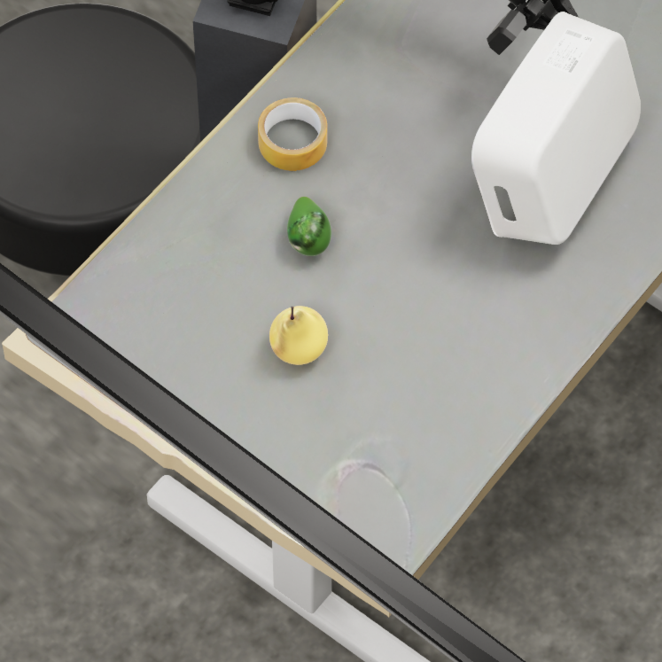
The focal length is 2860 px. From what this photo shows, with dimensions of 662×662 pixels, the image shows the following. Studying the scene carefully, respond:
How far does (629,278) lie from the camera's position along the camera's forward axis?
383.6 centimetres

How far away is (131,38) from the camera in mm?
4711

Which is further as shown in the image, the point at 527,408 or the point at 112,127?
the point at 112,127

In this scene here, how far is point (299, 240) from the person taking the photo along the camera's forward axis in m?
3.808

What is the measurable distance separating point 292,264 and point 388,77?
33.3 cm

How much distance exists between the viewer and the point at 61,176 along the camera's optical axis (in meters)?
4.575

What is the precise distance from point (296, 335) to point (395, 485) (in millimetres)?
233

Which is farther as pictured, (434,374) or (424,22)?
(424,22)

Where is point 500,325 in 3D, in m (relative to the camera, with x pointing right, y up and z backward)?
(0.225, 0.007, -3.799)

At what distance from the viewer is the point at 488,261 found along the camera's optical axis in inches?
151.51

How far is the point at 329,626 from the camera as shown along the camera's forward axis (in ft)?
14.364

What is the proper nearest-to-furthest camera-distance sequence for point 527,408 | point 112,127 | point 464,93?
point 527,408 < point 464,93 < point 112,127

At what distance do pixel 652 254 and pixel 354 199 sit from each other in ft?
1.351

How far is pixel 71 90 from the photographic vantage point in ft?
15.282

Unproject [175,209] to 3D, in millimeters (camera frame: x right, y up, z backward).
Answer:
(-211, 165, -3888)

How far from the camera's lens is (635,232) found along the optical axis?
3872 mm

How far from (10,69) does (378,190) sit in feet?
3.282
